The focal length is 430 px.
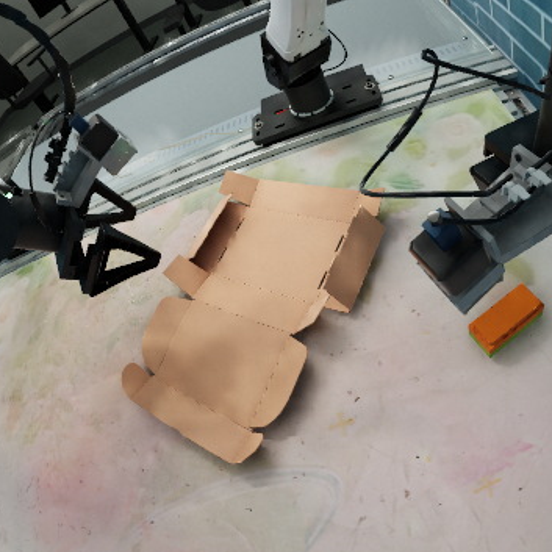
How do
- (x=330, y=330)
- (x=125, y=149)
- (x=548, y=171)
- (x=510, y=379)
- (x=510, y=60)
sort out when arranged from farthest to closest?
(x=510, y=60) → (x=330, y=330) → (x=125, y=149) → (x=510, y=379) → (x=548, y=171)

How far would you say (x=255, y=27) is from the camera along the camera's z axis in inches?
39.31

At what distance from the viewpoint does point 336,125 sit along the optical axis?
0.569 meters

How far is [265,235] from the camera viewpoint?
19.90 inches

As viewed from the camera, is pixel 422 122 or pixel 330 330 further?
pixel 422 122

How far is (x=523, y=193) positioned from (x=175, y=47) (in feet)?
3.880

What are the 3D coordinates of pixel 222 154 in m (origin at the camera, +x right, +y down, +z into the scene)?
(-0.086, -0.187, 0.645)

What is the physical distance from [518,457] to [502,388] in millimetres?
61

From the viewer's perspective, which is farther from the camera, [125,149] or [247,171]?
[247,171]

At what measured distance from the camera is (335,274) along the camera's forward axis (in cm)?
39.0

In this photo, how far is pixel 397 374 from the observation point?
1.172 feet

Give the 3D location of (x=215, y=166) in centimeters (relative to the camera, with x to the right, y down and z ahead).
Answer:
(-9.8, -16.7, 64.6)

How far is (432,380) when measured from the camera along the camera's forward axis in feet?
1.117

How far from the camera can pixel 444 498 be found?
11.29 inches

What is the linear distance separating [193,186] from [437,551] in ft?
1.923

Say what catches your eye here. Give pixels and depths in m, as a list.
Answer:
- brown cardboard box [222, 355]: 0.437 m

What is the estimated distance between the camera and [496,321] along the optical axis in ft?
1.035

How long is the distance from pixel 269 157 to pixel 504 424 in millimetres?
483
